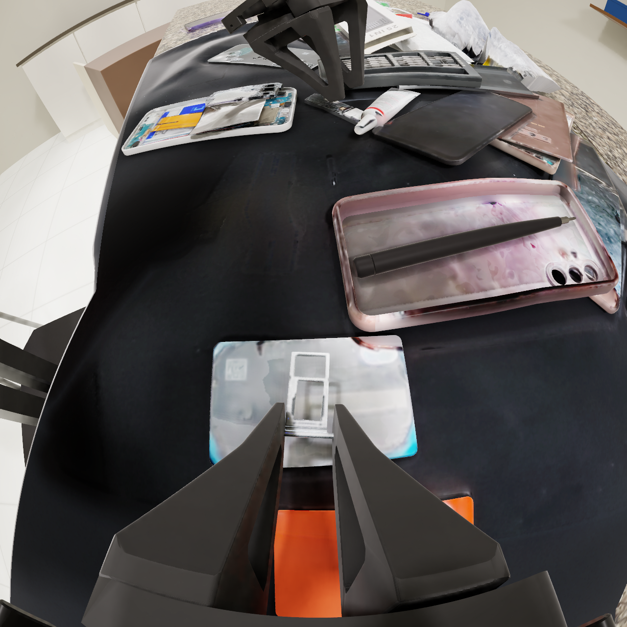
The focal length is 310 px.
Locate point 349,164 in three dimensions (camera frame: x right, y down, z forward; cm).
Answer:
(2.4, -10.1, 19.3)

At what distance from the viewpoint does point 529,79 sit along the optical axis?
0.730 feet

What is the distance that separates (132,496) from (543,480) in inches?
7.90

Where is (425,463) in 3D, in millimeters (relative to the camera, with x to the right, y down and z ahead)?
(48, 65, 117)

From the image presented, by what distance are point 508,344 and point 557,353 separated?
32 mm

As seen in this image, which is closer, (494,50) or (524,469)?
(524,469)

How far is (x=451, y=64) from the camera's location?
0.721 ft

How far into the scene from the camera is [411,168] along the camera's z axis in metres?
0.183

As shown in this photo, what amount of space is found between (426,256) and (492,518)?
131mm

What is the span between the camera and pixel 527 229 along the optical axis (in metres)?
0.141

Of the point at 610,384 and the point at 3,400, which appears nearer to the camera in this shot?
the point at 610,384

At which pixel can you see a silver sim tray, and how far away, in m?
(307, 427), 0.105 m

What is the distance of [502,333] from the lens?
0.449 feet

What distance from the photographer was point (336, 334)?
0.148 metres

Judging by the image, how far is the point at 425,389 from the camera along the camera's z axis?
0.430 ft

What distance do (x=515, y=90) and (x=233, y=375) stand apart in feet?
1.240

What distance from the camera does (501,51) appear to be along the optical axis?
0.233 m

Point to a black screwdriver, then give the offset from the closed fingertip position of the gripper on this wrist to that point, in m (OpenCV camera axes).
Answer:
[440, 249], offset (0.065, -0.069, 0.036)

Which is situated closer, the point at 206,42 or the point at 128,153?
the point at 128,153

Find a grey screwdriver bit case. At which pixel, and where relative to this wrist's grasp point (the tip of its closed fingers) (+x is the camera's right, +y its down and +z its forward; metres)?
(447, 75), offset (0.128, -0.260, 0.104)
